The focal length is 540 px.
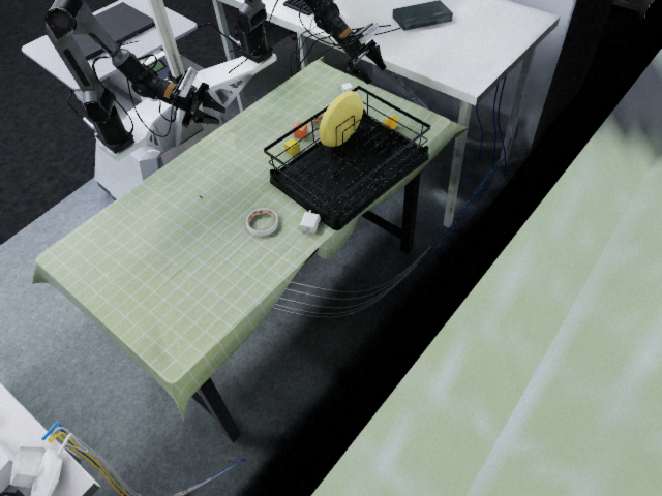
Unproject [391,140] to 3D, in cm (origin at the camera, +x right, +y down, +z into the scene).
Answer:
(19.2, -34.4, 170.4)

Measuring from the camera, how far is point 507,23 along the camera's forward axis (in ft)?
6.534

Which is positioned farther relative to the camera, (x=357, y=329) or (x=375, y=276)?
(x=375, y=276)

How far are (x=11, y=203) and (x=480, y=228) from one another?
2222 mm

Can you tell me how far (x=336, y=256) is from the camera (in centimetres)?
228.9

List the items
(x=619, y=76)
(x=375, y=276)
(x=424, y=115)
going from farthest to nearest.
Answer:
(x=619, y=76) > (x=375, y=276) > (x=424, y=115)

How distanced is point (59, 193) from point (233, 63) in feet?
4.132

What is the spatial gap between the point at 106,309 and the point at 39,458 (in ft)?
1.353

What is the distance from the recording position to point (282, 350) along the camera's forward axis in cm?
202.8

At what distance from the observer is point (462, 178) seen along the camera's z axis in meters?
2.534

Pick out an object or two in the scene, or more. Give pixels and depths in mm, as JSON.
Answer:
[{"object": "black box", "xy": [413, 14], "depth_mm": 2003}, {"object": "white tape roll", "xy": [265, 231], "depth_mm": 1495}, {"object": "yellow plate", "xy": [327, 128], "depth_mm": 1582}, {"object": "white block", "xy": [308, 226], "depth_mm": 1484}]

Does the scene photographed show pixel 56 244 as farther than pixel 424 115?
No

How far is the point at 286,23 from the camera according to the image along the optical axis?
210.2 centimetres

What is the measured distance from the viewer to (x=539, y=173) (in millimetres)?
2528

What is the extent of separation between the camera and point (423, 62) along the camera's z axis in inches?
73.53

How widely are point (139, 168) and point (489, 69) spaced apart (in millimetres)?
1298

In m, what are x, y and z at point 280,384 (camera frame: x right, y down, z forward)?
(-0.182, 0.497, 1.944)

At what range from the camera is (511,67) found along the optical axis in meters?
1.850
